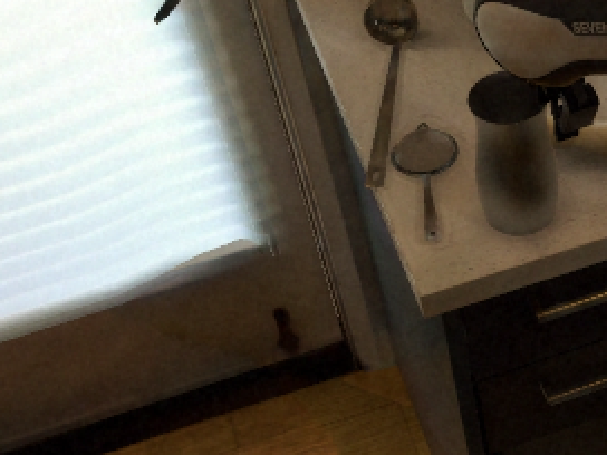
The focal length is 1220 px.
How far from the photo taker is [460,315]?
1.326 meters

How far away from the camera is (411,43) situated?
59.72 inches

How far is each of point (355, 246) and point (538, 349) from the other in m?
0.757

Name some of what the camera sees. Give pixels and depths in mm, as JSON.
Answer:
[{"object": "small mesh strainer", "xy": [416, 155], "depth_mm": 1352}, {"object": "silver cup", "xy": [516, 192], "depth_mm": 1215}, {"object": "metal ladle", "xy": [382, 12], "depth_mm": 1526}, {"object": "drawer", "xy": [505, 409], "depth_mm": 1439}]

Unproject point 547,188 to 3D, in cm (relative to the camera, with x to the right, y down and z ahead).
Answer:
(24.6, -3.9, 122.3)

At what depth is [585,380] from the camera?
143.8cm

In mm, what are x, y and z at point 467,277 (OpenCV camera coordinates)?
(167, 51, 1241)

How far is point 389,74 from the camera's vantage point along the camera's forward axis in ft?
4.855

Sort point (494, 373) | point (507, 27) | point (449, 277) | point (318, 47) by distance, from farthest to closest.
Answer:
point (318, 47) → point (494, 373) → point (449, 277) → point (507, 27)

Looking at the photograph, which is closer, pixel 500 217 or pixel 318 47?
pixel 500 217

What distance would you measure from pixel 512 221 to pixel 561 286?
4.39 inches

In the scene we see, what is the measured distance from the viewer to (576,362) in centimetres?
140.9

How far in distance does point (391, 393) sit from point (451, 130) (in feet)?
3.227

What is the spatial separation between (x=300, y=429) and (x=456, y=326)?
101.4 cm

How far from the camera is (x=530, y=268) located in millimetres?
1245

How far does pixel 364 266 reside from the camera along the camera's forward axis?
2.141 m

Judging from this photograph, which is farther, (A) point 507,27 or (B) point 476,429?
(B) point 476,429

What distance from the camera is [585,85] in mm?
1013
